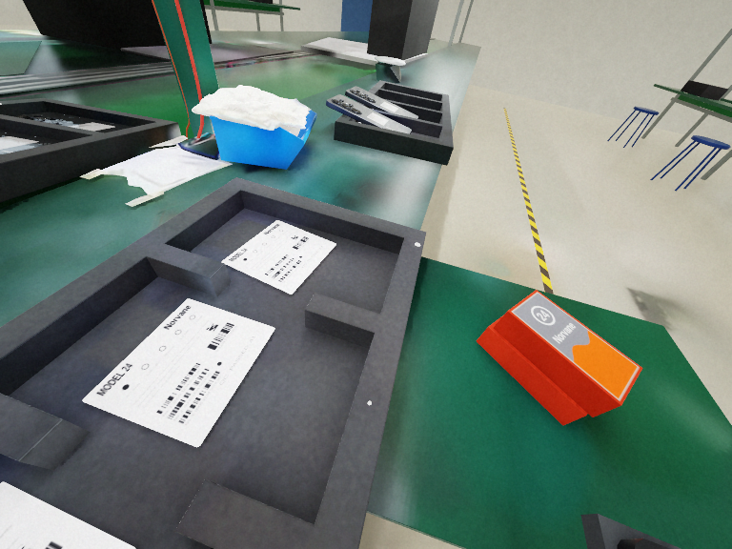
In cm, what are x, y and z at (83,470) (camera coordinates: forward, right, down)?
(12.6, -13.6, 9.4)

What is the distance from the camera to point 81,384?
0.151m

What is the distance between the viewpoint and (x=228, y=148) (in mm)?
368

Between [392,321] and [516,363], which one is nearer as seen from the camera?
[392,321]

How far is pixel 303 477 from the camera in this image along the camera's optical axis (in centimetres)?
13.7

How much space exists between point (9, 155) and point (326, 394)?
0.382 metres

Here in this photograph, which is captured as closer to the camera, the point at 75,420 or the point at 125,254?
the point at 75,420

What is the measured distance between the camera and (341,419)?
6.22 inches

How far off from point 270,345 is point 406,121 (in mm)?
554

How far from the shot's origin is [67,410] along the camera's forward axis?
0.142 m

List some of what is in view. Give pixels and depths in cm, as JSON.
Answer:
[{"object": "wipes", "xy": [291, 112], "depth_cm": 37.3}, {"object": "red box", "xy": [574, 389], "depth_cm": 36.4}, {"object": "white label card", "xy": [188, 348], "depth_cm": 17.2}, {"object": "dark grey foam tray", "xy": [291, 444], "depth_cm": 14.6}]

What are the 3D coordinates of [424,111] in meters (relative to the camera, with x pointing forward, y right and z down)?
(0.641, 0.143, -0.397)

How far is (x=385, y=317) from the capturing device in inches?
7.40

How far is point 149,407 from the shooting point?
14.6 cm

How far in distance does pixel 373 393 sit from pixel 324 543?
6.3 centimetres

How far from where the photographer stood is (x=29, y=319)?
0.151 meters

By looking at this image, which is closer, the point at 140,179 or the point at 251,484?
the point at 251,484
